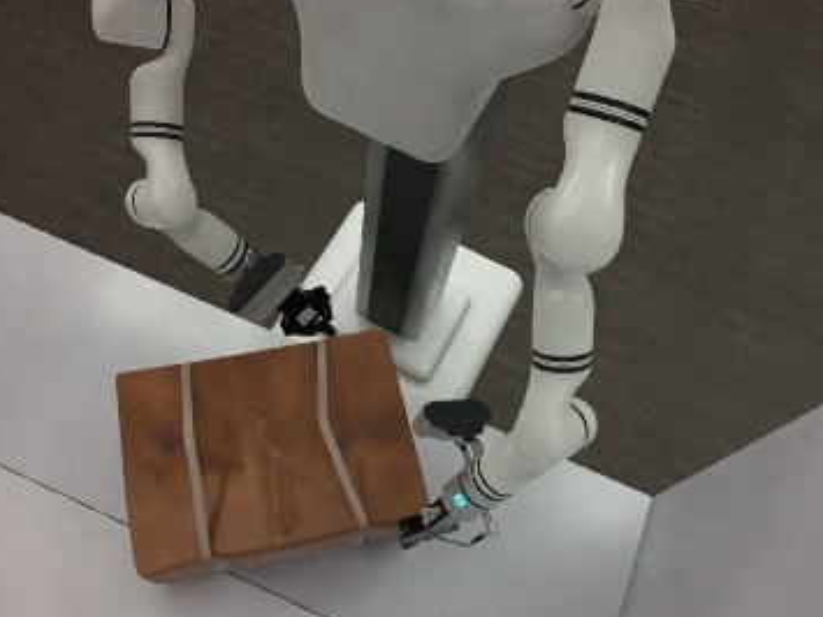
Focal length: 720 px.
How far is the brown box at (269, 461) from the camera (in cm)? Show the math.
True size ≈ 29.1 cm
Opposite edges: (250, 352), (286, 558)
Size in pixels = √((286 − 250)² + (558 − 352)²) = 209 px
Distance from the camera = focal length × true size ÷ size in pixels = 720 × 29.1 ÷ 209 = 100.2 cm
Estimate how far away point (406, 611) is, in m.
1.061
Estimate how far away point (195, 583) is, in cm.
105.0
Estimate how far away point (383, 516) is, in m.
0.957
